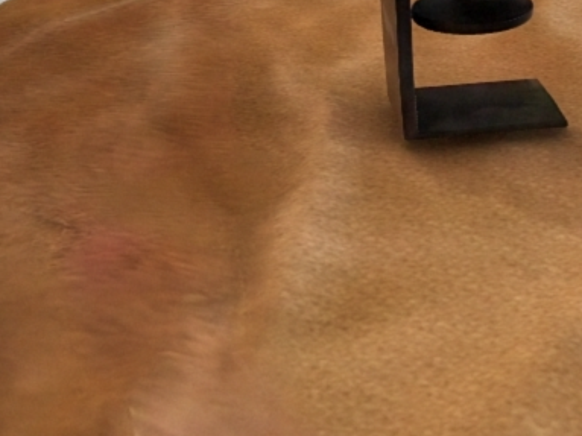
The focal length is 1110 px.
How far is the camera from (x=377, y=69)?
473 mm

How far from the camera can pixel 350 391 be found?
26.9cm

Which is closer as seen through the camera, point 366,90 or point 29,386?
point 29,386

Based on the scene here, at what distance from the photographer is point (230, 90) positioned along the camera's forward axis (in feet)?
1.508

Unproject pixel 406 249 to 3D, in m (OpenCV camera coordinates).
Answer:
(0.034, 0.009, 0.328)

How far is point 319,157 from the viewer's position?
38.7 cm

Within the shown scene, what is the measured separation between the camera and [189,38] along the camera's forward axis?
0.522 m

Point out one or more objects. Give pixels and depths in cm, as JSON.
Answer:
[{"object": "black clamp", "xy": [500, 107], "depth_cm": 41.0}]

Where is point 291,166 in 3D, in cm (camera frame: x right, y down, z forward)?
(0.0, -1.8, 38.6)

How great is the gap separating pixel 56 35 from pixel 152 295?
25.5cm

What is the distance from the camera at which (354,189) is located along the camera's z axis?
1.204 feet

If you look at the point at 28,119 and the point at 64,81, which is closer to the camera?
the point at 28,119

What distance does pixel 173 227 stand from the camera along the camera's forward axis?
0.350 meters

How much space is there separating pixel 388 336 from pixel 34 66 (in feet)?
0.868

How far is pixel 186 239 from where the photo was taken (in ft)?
1.122

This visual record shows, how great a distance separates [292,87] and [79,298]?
177mm

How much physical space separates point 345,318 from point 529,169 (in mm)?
108

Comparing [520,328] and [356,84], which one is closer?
[520,328]
